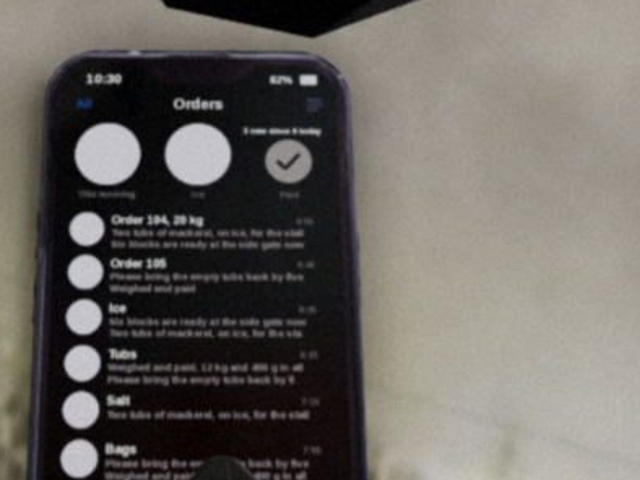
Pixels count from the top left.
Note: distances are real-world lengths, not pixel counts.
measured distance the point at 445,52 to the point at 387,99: 0.020 m
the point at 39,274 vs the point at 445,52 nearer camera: the point at 39,274
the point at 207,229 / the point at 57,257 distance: 0.035 m
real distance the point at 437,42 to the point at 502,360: 0.082 m
